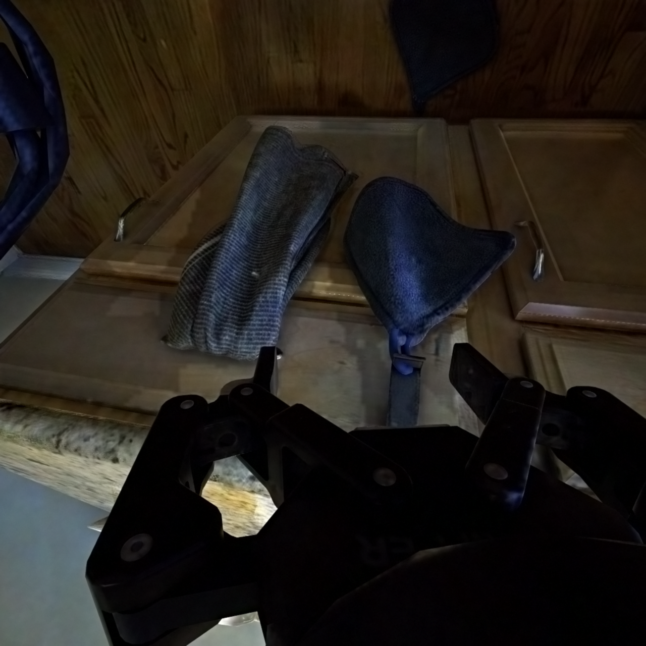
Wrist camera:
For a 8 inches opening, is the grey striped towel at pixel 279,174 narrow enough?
Yes.
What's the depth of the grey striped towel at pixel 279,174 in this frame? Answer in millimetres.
416 millimetres.
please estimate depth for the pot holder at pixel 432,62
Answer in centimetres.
73.3 centimetres.
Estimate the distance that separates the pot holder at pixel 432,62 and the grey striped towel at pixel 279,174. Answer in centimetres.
59.1 centimetres.
